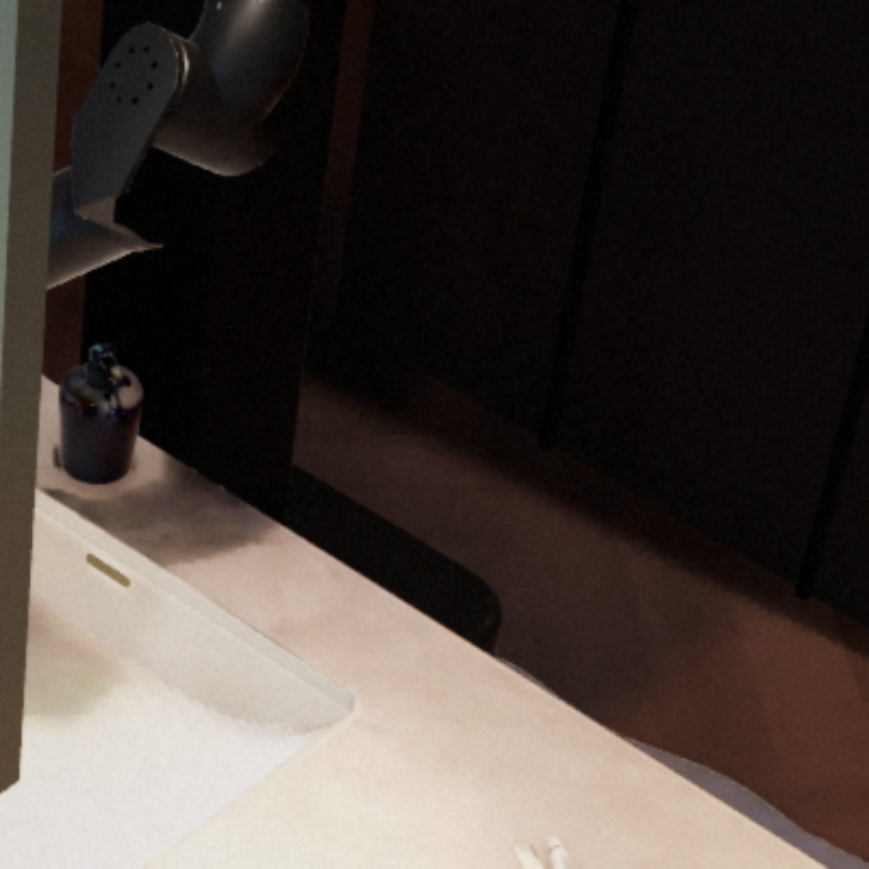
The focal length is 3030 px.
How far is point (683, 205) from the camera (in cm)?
353.1
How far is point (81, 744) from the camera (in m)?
2.41
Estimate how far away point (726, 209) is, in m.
3.49
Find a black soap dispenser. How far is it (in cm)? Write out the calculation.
Pixel: (103, 433)
Endpoints: (58, 413), (140, 413)
Size in pixels = 140 - 58 = 82 px
True size ≈ 6.6 cm
Depth = focal length × true size / size in pixels = 3030 × 6.6 / 82 = 243.9 cm
